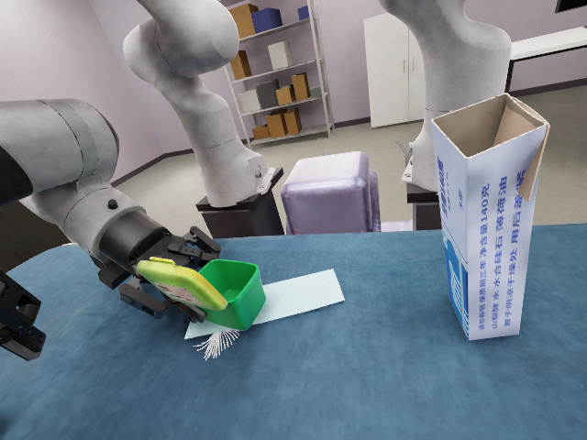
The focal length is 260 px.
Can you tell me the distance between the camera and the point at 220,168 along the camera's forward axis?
0.602 metres

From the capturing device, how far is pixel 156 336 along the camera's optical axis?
1.180 ft

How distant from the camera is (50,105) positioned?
0.968 ft

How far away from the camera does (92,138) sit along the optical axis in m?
0.317

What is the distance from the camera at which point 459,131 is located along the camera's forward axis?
7.49 inches

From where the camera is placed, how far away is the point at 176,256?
371 millimetres

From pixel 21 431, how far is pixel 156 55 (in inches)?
22.90

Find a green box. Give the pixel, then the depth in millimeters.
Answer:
(228,290), 397 millimeters

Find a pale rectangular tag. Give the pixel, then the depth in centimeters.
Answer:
(315, 288), 36.7 centimeters

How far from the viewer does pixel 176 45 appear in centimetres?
47.2

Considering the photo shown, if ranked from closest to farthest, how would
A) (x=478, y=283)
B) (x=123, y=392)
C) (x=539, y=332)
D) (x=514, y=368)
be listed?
1. (x=478, y=283)
2. (x=514, y=368)
3. (x=539, y=332)
4. (x=123, y=392)

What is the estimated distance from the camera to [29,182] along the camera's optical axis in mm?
273

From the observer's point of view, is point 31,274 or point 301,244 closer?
point 301,244

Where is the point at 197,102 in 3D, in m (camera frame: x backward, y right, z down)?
(-0.543, -0.197, -0.242)

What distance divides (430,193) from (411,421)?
1.203 feet

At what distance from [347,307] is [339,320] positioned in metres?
0.021

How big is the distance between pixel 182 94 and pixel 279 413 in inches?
22.46

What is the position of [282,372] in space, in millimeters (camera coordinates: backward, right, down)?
(-279, -11, 161)

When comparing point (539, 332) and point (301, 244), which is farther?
point (301, 244)
